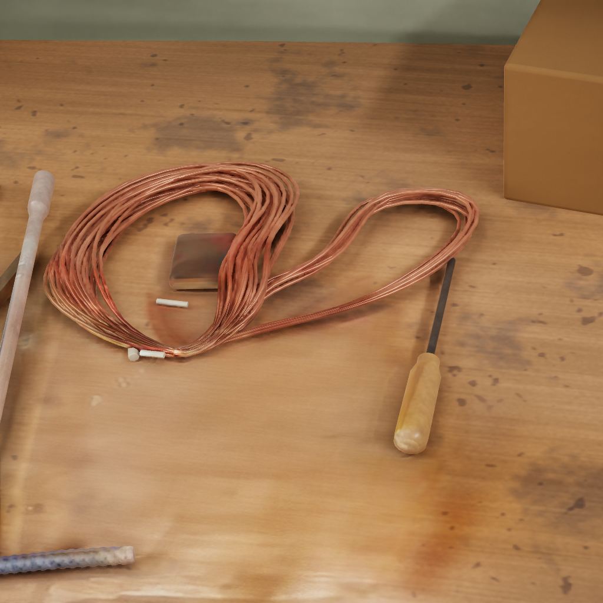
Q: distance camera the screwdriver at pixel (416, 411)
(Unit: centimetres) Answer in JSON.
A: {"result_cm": 118}
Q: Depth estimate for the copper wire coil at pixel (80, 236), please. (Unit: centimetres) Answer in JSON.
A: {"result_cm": 135}
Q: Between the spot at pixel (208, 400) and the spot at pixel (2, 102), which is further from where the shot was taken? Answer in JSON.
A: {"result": "spot at pixel (2, 102)"}
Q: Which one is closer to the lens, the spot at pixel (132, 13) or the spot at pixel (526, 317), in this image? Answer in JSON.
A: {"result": "spot at pixel (526, 317)"}
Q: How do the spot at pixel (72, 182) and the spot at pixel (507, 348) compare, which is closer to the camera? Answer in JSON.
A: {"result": "spot at pixel (507, 348)"}
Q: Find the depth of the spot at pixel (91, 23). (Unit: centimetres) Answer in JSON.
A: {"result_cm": 169}
